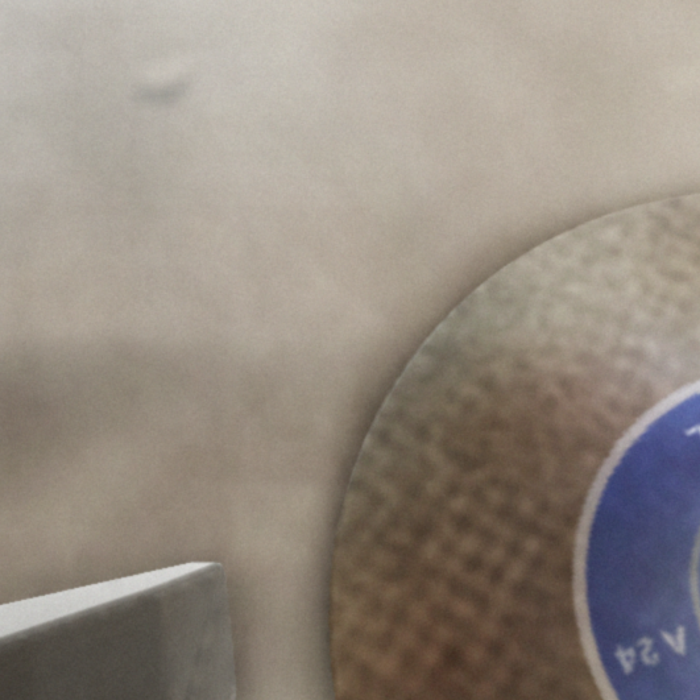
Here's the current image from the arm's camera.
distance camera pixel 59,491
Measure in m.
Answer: about 0.104 m
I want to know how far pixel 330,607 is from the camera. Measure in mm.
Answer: about 92 mm
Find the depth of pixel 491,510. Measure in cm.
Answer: about 9.4 cm
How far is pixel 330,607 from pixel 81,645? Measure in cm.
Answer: about 4.6 cm
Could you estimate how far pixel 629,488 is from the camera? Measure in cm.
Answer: about 9.4 cm
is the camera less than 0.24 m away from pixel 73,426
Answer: yes
